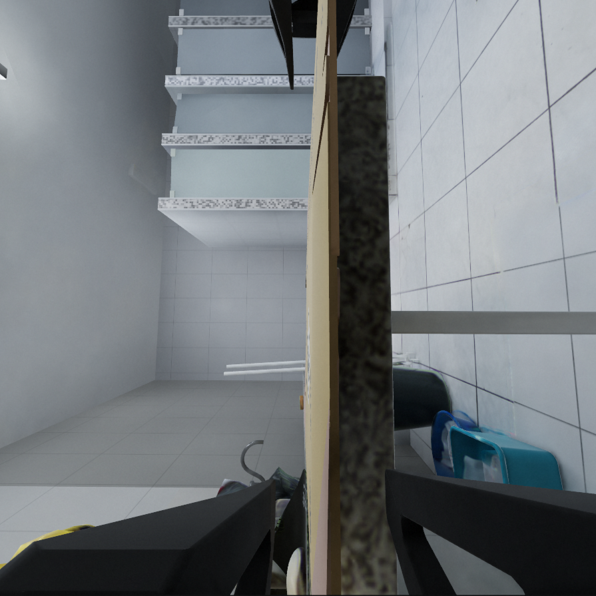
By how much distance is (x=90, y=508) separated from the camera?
1.39 m

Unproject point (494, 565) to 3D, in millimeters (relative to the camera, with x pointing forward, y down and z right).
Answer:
(47, 40, 30)

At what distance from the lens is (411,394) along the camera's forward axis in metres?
1.46

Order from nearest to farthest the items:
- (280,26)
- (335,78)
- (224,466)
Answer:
(335,78) → (280,26) → (224,466)

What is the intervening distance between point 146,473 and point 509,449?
172.2cm

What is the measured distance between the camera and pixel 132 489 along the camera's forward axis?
1.53 m

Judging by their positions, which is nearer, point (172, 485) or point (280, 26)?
point (280, 26)

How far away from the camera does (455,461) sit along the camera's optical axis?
43.70 inches

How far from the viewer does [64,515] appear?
1.34m

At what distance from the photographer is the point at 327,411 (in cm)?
10.5

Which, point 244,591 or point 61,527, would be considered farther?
point 61,527

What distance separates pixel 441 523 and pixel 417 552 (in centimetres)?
2.5

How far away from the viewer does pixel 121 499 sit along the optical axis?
1451 millimetres

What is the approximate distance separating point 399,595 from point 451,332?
0.41 metres

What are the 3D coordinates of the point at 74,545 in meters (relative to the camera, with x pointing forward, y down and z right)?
(0.033, 0.026, -0.023)

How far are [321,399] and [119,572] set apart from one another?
0.339ft

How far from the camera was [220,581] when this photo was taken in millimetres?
40
